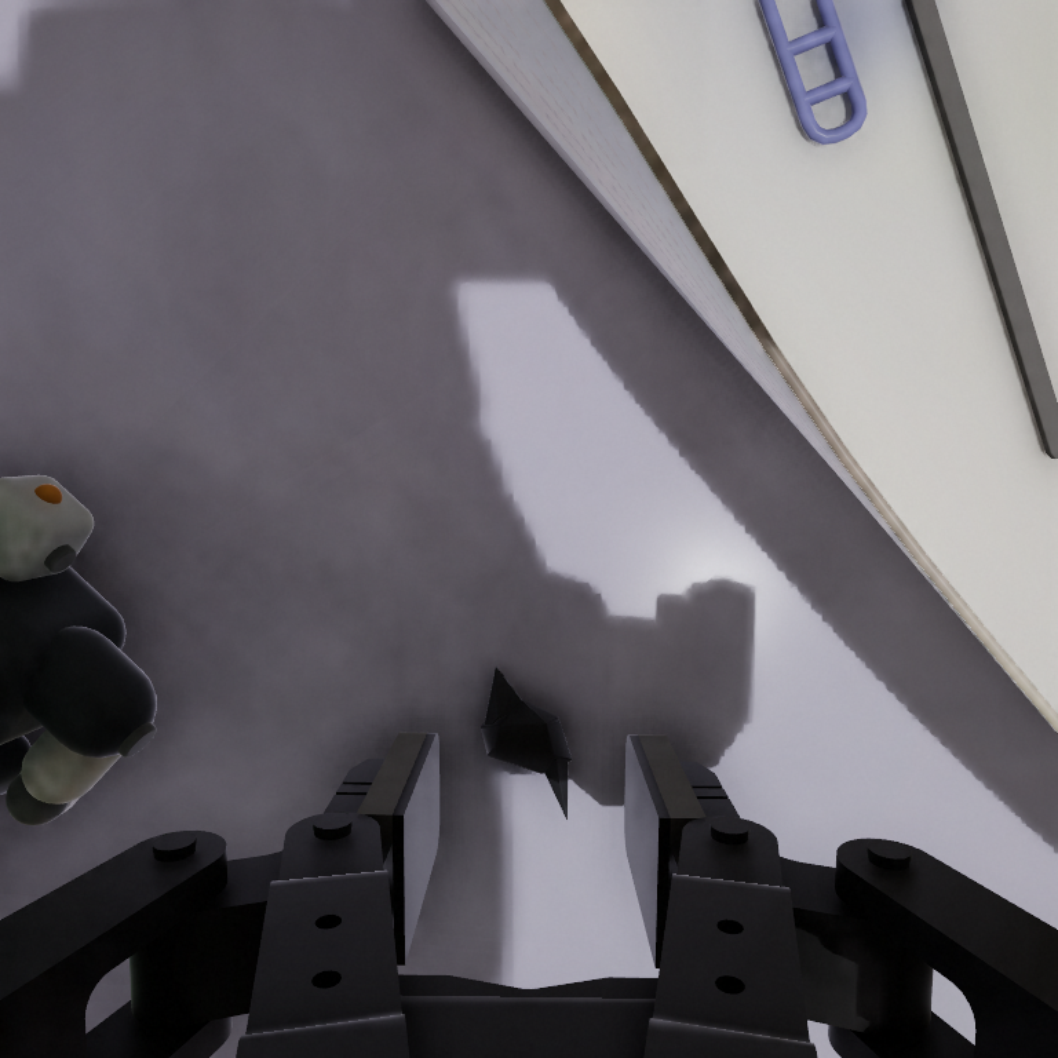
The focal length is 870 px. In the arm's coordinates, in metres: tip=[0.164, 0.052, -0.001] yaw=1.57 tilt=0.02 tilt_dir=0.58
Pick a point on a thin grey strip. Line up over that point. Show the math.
Thin grey strip: at (995, 241)
Going straight down, the gripper lands at: (531, 768)
Error right in the picture ≈ 0.080 m
Error up in the picture ≈ 0.097 m
Picture right, in the arm's axes = (cos(yaw), sin(yaw)) = (cos(1.57), sin(1.57)) = (0.001, 1.000)
Picture up, in the arm's axes = (-sin(yaw), cos(yaw)) = (-1.000, 0.001)
Move = error right × picture right + error up × picture up = 0.080 × (0.001, 1.000) + 0.097 × (-1.000, 0.001) = (-0.097, 0.080) m
New position = tip + move = (0.164, 0.052) + (-0.097, 0.080) = (0.067, 0.132) m
Length of the move = √((-0.097)² + 0.080²) = 0.126 m
Lined up before the move (within 0.02 m)? 0.126 ≥ 0.02, so no
